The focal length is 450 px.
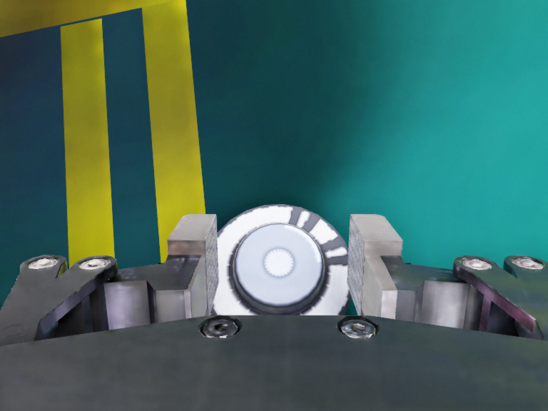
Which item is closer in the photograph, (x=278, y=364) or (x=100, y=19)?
(x=278, y=364)

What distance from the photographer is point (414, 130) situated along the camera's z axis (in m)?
0.132

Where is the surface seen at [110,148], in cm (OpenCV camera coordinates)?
(-5.3, -1.9, 14.5)

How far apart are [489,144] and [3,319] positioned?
0.123 metres

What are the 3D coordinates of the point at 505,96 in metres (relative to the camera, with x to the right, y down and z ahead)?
(0.067, -0.031, 0.129)

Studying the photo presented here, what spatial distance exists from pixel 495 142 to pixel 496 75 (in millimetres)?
20

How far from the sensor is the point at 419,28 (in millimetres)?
136

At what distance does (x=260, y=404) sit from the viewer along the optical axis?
4.0 centimetres

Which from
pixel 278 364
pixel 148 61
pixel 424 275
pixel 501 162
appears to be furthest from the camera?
pixel 148 61

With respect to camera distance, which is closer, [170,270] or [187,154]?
[170,270]

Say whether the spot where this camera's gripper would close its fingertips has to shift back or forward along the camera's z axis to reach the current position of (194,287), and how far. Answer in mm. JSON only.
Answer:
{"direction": "back", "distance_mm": 27}

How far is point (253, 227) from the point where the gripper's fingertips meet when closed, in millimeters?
21

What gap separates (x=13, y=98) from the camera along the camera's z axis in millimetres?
153

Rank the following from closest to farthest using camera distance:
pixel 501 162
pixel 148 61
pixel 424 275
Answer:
pixel 424 275 → pixel 501 162 → pixel 148 61

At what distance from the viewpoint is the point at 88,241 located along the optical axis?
0.462 feet

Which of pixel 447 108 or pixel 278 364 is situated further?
pixel 447 108

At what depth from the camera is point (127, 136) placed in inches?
5.70

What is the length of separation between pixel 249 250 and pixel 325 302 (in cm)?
2.4

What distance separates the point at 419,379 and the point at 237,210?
0.096m

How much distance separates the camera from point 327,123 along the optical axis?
0.136m

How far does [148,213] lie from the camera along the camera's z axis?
0.458 feet

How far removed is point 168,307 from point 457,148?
0.309 ft

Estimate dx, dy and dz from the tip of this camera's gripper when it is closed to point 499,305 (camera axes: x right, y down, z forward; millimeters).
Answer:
(32, 4, -37)

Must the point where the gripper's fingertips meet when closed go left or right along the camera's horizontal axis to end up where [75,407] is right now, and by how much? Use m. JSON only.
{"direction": "left", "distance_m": 0.020}

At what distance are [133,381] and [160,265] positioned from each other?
0.043 meters

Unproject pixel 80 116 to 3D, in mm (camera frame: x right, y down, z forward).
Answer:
(-64, -29, 148)

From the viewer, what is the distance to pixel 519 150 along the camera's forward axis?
12.7 cm
